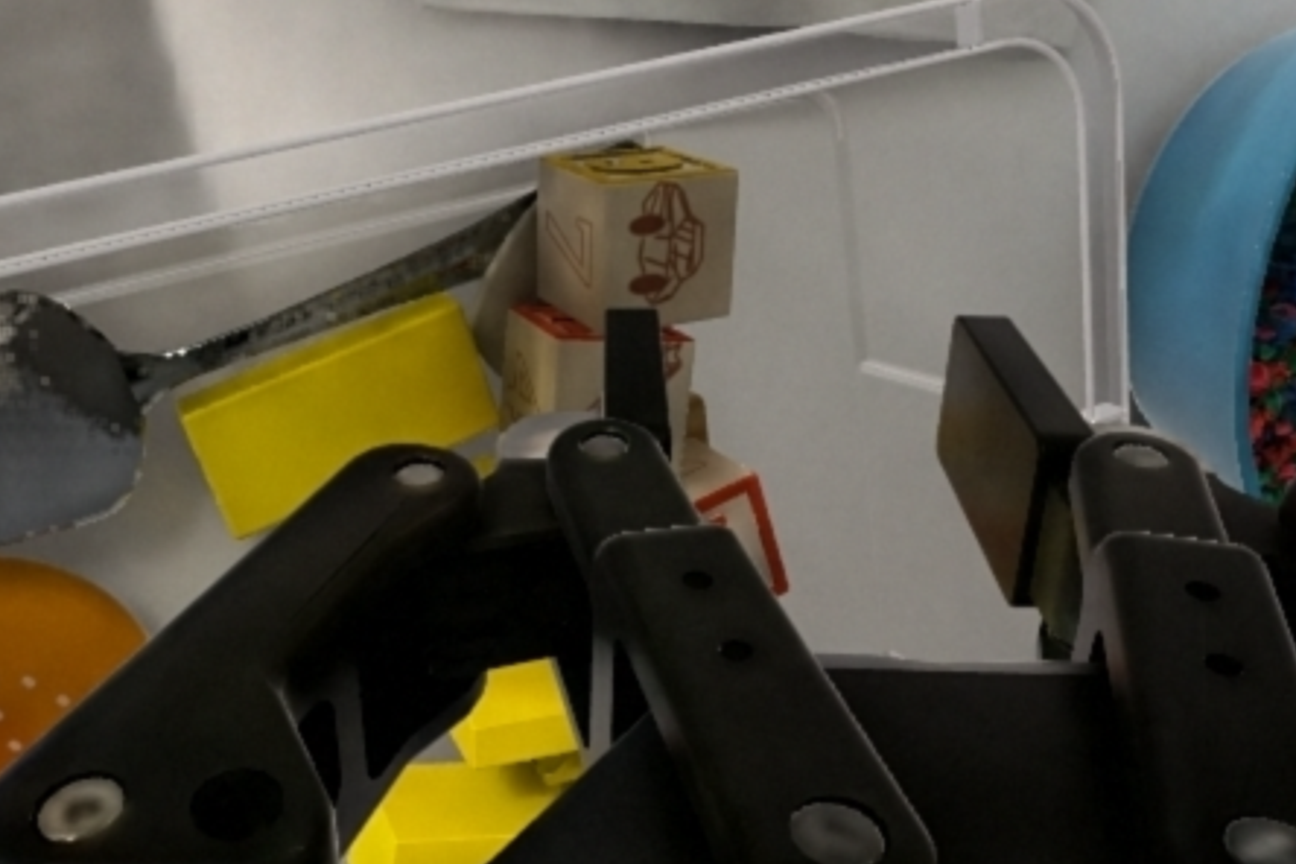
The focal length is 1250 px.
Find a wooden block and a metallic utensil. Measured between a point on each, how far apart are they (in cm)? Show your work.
Wooden block: pixel (620, 229), depth ≈ 23.4 cm
Metallic utensil: pixel (24, 404), depth ≈ 23.4 cm
Difference across the image ≈ 11.7 cm
Depth difference = 23.4 - 23.4 = 0.0 cm
Total distance = √(difference across the image² + depth difference²) = √(11.7² + 0.0²) = 11.7 cm
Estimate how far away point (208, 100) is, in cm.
24.3
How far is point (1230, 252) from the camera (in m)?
0.278
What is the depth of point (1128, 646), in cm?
9.1
